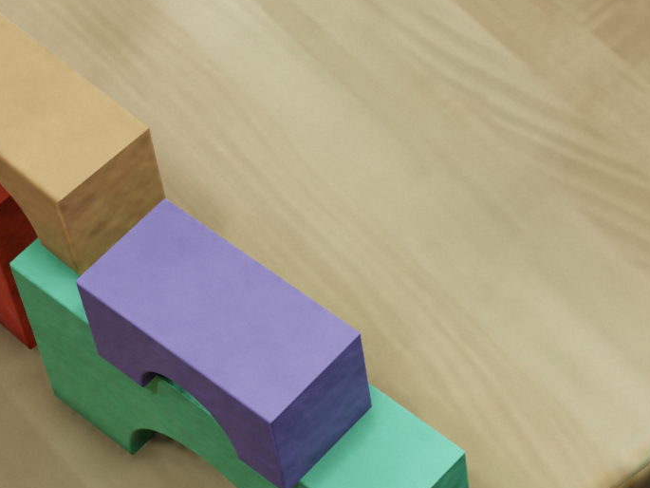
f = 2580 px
Prompt: From where the camera sits, does the purple small arch block at (234,336) lie nearer than the surface at (618,325)?
Response: Yes

Prompt: Camera-to-surface at (592,289) range? I need it in cm.
Response: About 83.2 centimetres

Prompt: Who's farther from the camera here, the surface at (322,33) or the surface at (247,451)?
Response: The surface at (322,33)

Prompt: Please verify whether the lens is less than 40 centimetres from the surface at (325,270).
Response: No

